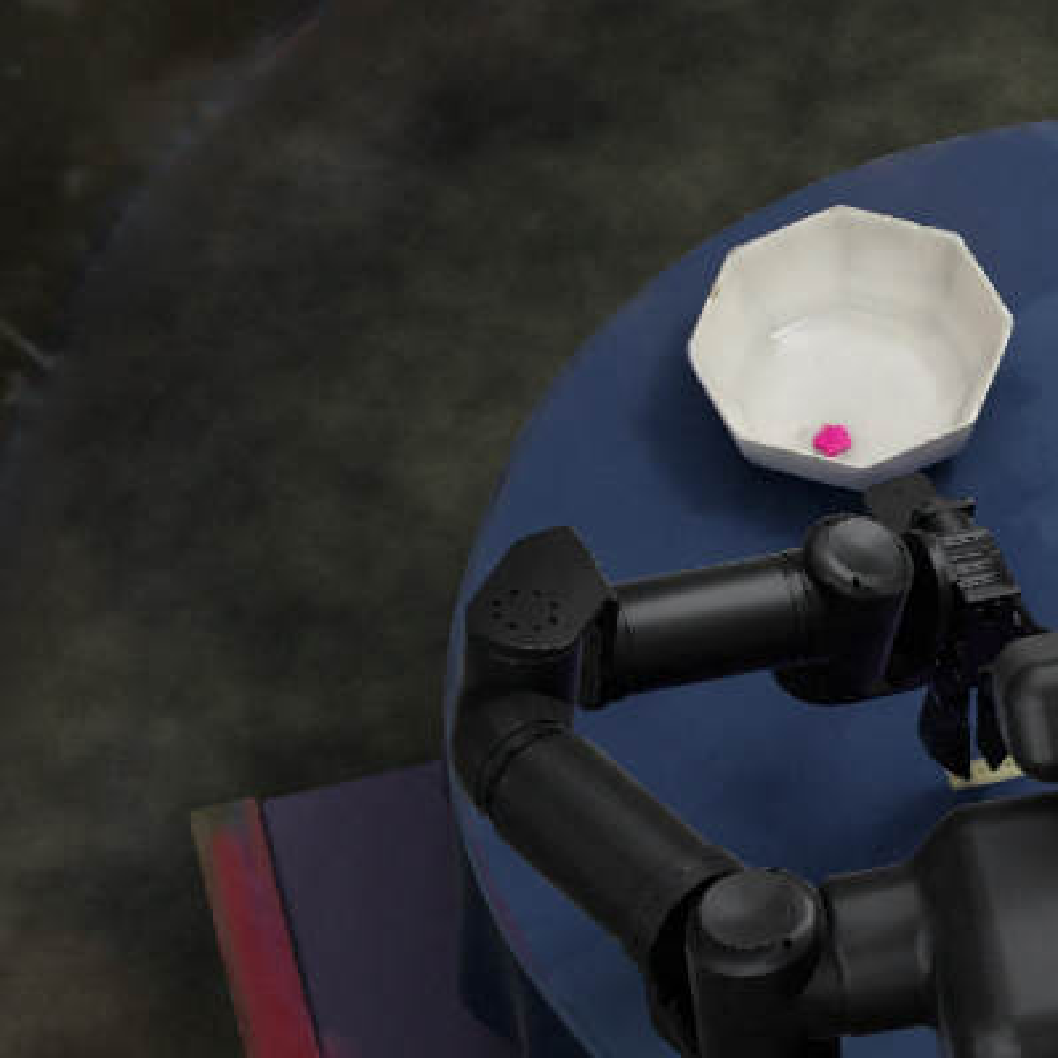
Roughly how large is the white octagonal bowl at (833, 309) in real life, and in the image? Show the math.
Actual size ≈ 21.9 cm
Edge pixels: (704, 308), (991, 384)
Size in pixels = √((991 − 704)² + (384 − 308)²) = 297 px
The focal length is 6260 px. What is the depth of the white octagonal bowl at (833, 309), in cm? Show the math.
Distance = focal length × actual size ÷ size in pixels = 6260 × 21.9 ÷ 297 = 461.6 cm
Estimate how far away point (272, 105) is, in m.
5.84
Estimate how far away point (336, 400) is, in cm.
562.5
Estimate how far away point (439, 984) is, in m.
4.70
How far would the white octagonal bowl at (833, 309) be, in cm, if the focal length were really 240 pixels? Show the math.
Distance = focal length × actual size ÷ size in pixels = 240 × 21.9 ÷ 297 = 17.7 cm
